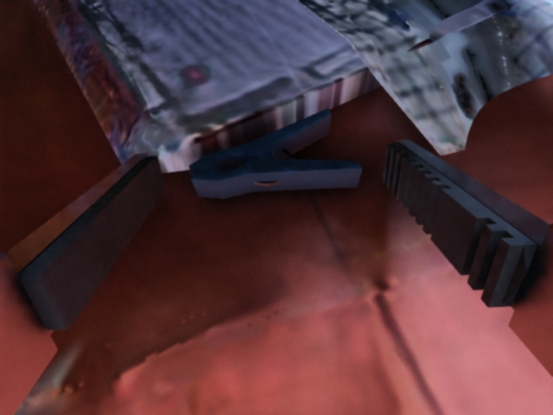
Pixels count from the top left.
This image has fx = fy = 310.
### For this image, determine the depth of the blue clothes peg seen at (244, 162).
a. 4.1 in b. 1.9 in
a.

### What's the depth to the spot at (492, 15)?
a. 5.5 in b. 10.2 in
a.

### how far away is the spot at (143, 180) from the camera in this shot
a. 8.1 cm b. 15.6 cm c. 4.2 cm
a.

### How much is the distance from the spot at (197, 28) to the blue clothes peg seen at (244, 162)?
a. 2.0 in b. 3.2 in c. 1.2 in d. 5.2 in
b.

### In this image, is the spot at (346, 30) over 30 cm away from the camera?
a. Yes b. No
b.

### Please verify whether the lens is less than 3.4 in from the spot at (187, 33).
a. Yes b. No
b.

